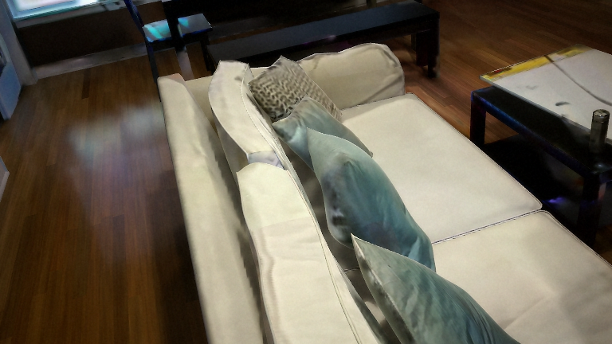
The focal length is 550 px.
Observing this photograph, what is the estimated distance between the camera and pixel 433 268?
1.424 meters

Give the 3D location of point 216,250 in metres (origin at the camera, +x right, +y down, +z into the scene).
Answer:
(-0.195, 0.171, 1.188)

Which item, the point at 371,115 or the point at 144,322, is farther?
the point at 371,115

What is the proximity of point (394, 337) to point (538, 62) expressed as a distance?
185.3 centimetres

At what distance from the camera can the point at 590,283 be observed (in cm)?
135.2

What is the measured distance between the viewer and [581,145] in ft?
6.625

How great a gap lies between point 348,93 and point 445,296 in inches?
55.56

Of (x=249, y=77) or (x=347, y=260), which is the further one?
(x=249, y=77)

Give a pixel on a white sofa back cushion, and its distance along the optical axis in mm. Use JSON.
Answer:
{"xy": [284, 230], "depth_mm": 1118}

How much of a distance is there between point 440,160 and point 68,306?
5.283ft

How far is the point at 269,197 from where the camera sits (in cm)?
121.0

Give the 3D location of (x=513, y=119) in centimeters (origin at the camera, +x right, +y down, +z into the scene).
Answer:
(85.5, -21.8, 224.9)

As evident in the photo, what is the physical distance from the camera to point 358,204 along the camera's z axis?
52.19 inches

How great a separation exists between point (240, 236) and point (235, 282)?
0.933 feet

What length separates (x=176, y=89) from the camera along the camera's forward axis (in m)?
2.014

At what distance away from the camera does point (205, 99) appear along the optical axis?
2312mm

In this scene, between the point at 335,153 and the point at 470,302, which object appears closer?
the point at 470,302

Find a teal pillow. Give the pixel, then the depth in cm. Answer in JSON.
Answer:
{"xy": [409, 309], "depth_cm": 106.6}

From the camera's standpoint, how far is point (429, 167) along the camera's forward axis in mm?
1882
